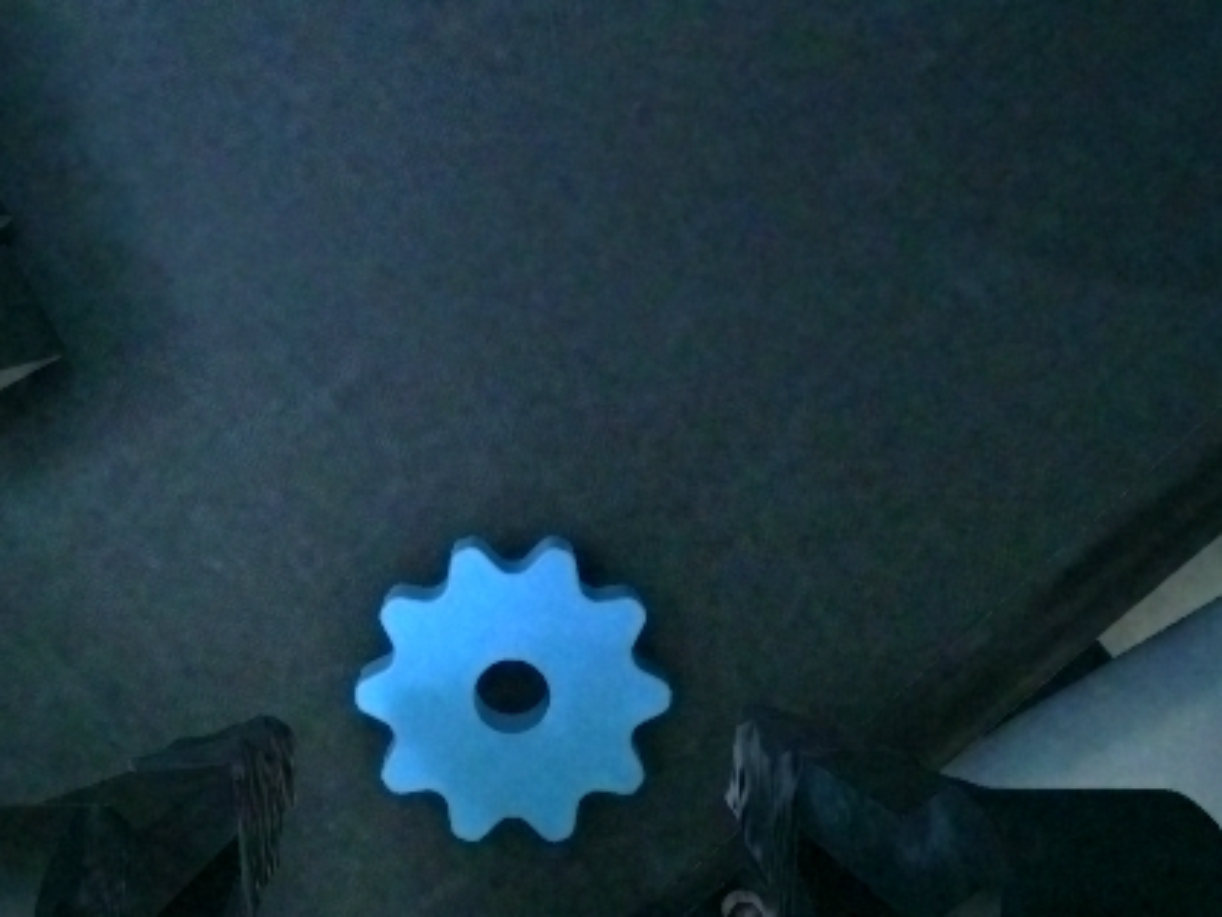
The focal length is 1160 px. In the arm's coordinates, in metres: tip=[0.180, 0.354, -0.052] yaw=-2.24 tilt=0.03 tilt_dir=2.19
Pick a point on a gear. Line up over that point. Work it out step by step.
Gear: pixel (513, 615)
Going straight down, the gripper lands at: (509, 673)
Error right in the picture ≈ 0.001 m
Error up in the picture ≈ 0.013 m
Picture right, in the arm's axes = (cos(yaw), sin(yaw)) = (cos(-2.24), sin(-2.24)) = (-0.620, -0.784)
Picture up, in the arm's axes = (-sin(yaw), cos(yaw)) = (0.784, -0.620)
Move = error right × picture right + error up × picture up = 0.001 × (-0.620, -0.784) + 0.013 × (0.784, -0.620) = (0.010, -0.009) m
Target = tip + move = (0.180, 0.354) + (0.010, -0.009) = (0.190, 0.345) m
Length of the move = √(0.010² + (-0.009)²) = 0.013 m
Lined up before the move (within 0.02 m)? 0.013 < 0.02, so yes
